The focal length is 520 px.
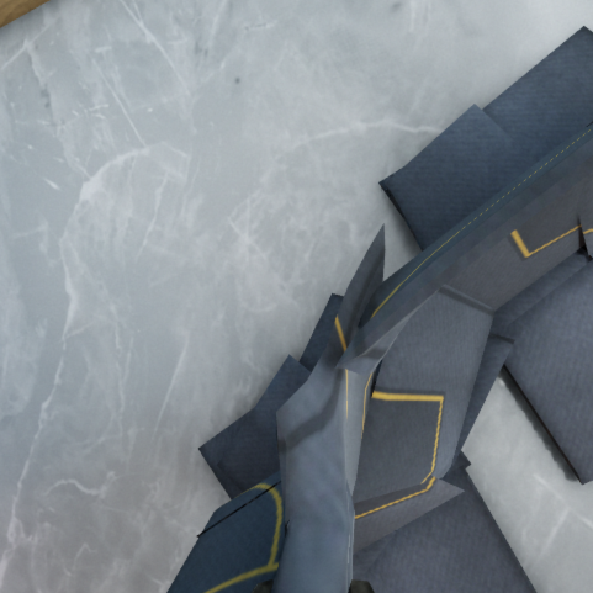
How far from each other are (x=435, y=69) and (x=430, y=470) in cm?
19.2

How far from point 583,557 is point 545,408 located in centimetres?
7.5

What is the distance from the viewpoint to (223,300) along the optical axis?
28.8 centimetres

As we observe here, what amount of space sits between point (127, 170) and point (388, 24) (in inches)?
6.54

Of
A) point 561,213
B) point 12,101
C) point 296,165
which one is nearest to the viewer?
point 561,213

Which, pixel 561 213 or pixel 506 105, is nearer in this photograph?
pixel 561 213

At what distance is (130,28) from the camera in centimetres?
29.7

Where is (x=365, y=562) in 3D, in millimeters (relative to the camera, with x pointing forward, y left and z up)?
(250, -33, -125)

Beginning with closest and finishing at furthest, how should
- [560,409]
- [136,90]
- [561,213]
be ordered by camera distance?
[561,213], [560,409], [136,90]

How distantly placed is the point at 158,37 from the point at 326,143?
0.119 m

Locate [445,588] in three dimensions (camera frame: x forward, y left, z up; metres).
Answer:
(0.255, -0.072, -0.140)

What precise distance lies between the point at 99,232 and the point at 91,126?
0.063 metres

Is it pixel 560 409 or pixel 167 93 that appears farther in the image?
pixel 167 93

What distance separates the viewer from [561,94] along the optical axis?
0.765 feet

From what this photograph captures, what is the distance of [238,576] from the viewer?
5.99 inches

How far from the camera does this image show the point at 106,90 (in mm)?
302

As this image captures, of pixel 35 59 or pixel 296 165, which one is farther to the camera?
pixel 35 59

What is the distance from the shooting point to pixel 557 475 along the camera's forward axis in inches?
9.85

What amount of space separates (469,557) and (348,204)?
7.21 inches

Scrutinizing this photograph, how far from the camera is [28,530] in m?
0.322

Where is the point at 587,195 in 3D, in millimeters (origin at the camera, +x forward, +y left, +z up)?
(176, -101, 35)

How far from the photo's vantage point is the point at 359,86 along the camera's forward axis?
266 millimetres

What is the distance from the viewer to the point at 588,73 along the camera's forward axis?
231 millimetres
